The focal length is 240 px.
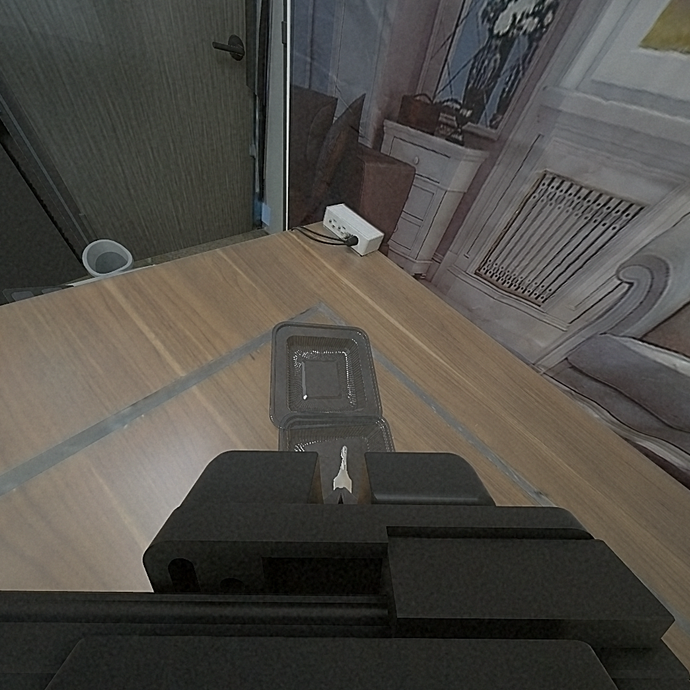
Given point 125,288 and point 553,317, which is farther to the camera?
point 553,317

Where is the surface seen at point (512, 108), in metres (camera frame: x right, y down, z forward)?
(0.249, -0.352, 0.363)

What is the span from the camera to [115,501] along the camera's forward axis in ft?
0.745

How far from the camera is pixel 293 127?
58.7 centimetres

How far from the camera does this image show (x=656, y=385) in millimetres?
412

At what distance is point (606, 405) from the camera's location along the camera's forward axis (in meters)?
0.485

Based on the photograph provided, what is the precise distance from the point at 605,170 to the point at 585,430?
1.445 feet

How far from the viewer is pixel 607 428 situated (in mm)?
492

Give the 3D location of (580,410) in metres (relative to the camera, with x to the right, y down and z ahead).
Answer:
(0.482, 0.135, 0.499)

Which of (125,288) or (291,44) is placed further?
(291,44)

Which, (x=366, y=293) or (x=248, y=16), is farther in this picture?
(x=248, y=16)

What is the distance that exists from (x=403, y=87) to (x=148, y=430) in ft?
2.155

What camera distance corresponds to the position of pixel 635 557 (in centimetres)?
34.9

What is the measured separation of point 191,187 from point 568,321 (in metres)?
1.839

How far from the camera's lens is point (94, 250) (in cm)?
110.4

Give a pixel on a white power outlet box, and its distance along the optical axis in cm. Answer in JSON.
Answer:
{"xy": [370, 240], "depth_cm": 55.5}

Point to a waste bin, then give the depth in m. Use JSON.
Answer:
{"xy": [95, 261], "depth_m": 1.104}

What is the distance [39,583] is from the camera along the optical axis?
0.189 m

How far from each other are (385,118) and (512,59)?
0.207 meters
